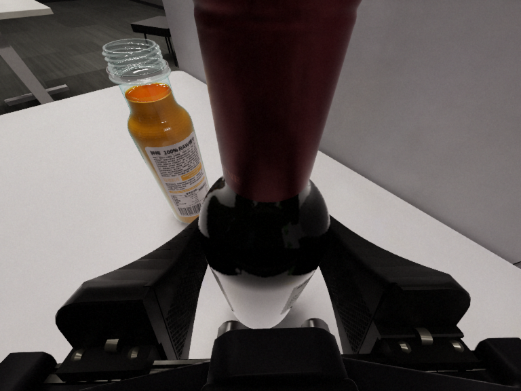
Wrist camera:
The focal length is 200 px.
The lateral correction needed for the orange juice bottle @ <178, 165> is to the left.
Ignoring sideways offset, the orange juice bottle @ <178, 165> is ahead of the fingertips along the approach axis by 75 millimetres.
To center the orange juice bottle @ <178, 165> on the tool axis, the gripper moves 76 millimetres left and 14 millimetres up.
